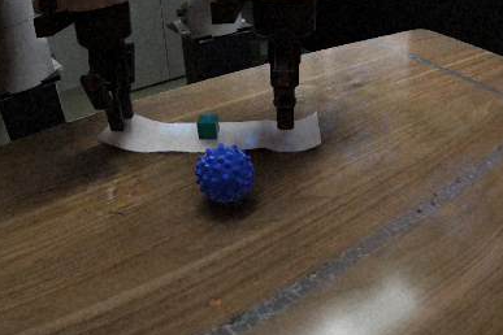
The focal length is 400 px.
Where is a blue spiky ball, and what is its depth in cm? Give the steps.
Pixel: (221, 164)
Edges: (196, 168), (253, 178)
Apparent size = √((253 − 196)² + (178 − 168)²) = 58 px
Actual size ≈ 6.0 cm
Depth = focal length × actual size / apparent size = 400 × 6.0 / 58 = 41.4 cm
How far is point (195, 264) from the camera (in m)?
0.346
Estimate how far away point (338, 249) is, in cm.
36.6
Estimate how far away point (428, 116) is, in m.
0.597
